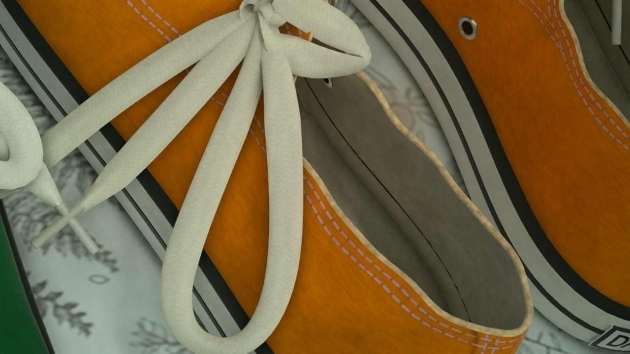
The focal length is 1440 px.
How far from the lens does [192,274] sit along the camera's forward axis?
353 millimetres

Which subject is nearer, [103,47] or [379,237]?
[103,47]

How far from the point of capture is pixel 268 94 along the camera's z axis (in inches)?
13.64

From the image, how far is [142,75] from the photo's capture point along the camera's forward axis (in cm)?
35.7

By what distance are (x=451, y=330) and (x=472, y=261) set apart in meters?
0.05

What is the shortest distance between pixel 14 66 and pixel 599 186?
0.17 m

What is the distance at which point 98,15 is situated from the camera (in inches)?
14.86

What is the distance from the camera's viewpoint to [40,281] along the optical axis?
1.273 feet

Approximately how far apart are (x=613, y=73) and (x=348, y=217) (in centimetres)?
10.7

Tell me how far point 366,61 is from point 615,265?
3.74 inches

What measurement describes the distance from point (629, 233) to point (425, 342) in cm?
7.9

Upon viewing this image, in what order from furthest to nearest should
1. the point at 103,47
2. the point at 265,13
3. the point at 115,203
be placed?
the point at 115,203, the point at 103,47, the point at 265,13

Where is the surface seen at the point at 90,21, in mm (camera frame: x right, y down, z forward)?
(-59, -41, 379)

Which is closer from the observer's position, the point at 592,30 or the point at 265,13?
the point at 265,13

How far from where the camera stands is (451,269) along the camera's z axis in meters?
0.40

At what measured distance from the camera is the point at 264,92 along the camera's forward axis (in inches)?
13.67

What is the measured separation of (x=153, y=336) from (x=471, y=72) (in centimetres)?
12.0

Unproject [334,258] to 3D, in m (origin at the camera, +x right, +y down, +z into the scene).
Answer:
(0.005, 0.020, 0.349)

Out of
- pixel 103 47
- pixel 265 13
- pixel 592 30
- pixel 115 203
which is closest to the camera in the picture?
pixel 265 13

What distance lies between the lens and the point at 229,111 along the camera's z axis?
352 mm

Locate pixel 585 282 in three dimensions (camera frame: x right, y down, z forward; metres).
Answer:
(0.076, 0.029, 0.403)

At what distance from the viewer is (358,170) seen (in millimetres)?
410

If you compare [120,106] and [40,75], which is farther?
[40,75]
